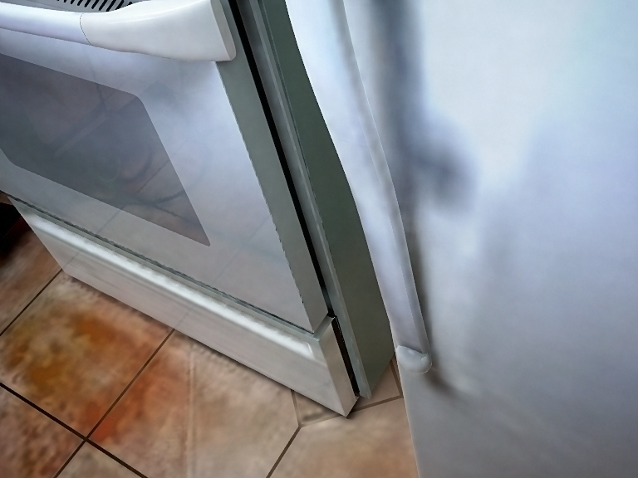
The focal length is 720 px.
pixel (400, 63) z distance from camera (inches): 15.8
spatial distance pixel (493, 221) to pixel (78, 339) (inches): 48.6
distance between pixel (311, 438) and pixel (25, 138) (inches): 27.0
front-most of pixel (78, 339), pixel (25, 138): pixel (25, 138)
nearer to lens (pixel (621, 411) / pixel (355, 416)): pixel (621, 411)
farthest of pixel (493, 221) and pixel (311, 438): pixel (311, 438)
